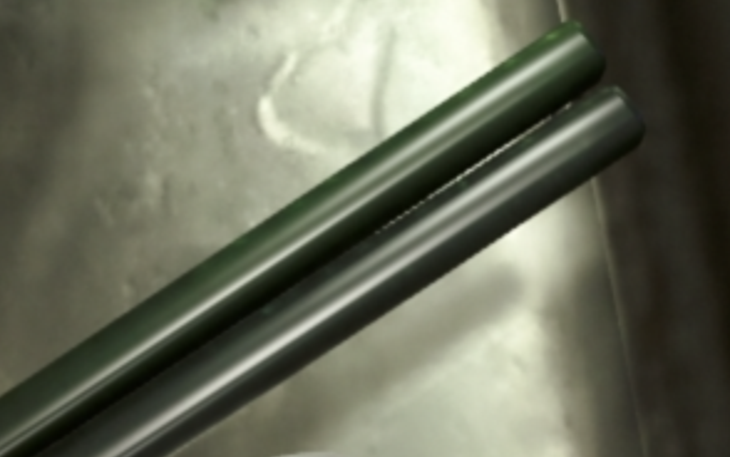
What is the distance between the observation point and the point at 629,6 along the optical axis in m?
0.253

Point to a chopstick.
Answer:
[189,398]

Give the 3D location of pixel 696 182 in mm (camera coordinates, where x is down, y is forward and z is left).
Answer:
(-7, 234, -52)

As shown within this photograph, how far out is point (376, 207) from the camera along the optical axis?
16.4cm

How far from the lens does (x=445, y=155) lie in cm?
16.5

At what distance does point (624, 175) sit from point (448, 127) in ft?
0.287

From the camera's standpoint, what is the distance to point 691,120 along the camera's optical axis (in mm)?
233

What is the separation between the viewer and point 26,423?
0.157 metres

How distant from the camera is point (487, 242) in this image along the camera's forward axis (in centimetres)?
16.4

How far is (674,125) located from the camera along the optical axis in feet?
0.790

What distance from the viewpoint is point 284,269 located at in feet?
0.531

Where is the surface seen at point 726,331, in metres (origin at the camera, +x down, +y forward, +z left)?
(0.016, 0.226, -0.055)
